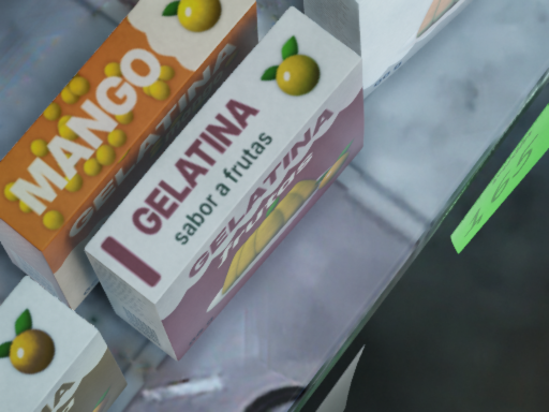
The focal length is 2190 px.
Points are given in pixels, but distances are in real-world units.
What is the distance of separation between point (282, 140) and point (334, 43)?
30mm

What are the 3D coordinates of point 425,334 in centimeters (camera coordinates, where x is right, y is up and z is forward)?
(5.7, -4.8, 82.7)

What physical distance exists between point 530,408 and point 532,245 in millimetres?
63

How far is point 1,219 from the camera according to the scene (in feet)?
1.868

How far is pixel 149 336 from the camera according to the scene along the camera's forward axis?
0.639m

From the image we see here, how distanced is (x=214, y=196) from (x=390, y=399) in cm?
26.8

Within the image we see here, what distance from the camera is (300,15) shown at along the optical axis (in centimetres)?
58.2

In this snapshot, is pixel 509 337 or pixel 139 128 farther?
pixel 509 337

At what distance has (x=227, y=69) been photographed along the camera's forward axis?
607 mm

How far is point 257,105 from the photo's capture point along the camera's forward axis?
577 millimetres

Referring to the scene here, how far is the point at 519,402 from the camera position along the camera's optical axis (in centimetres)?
82.1

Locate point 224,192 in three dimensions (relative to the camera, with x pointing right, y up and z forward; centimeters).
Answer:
(-1.3, 0.4, 57.1)

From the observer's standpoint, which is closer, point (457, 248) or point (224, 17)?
point (224, 17)

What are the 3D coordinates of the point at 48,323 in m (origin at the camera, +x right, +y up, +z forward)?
(-0.058, -0.030, 0.564)

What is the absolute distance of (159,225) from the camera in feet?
1.867

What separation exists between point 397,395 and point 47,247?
0.921ft

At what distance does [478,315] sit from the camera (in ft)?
2.717

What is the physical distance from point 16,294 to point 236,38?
92mm

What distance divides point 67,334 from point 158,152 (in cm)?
6.6

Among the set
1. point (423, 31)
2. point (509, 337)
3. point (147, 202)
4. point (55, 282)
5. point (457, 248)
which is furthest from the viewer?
point (509, 337)

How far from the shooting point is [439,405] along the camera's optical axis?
0.821 metres

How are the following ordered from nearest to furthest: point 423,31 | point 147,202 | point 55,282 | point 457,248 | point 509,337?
point 147,202 < point 55,282 < point 423,31 < point 457,248 < point 509,337

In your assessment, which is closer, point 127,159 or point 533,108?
point 127,159
